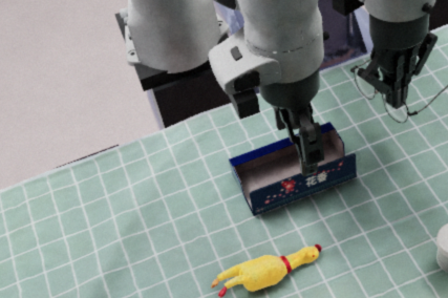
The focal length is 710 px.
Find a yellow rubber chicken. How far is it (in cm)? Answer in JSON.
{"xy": [264, 274], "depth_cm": 91.9}
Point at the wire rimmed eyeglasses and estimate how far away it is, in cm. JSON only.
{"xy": [401, 115], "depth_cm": 102.9}
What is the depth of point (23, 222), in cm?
106.8
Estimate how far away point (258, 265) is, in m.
0.923
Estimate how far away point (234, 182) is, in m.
1.056
